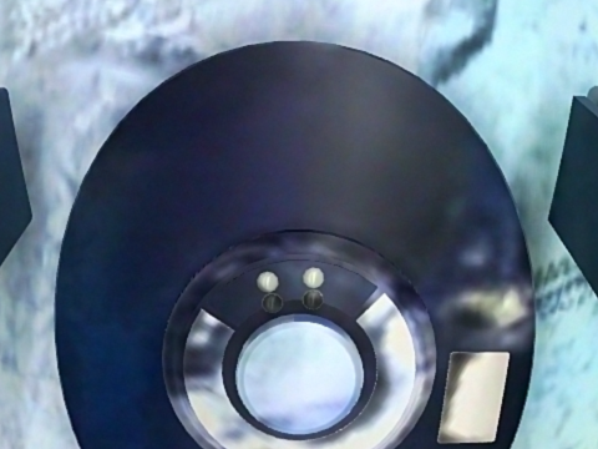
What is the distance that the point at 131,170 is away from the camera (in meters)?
0.09

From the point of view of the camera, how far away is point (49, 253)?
96mm

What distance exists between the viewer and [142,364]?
0.09m

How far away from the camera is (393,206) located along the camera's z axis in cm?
8.8

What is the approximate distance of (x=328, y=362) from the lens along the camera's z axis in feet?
0.28

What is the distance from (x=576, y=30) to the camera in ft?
0.30

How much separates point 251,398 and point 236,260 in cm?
2.1

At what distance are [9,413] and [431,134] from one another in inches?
3.54

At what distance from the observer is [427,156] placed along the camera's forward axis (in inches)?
3.44

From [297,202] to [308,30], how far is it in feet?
0.09

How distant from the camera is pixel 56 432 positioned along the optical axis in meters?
0.10

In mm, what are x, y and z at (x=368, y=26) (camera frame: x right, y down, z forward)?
(11, -32, 92)

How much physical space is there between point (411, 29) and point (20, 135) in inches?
2.69

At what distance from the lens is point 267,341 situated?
0.08m

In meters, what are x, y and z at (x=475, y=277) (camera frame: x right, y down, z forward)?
(0.027, 0.009, 0.090)

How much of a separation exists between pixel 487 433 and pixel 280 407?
3.6cm

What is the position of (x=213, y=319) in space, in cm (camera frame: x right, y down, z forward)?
(-1.2, 1.4, 8.7)
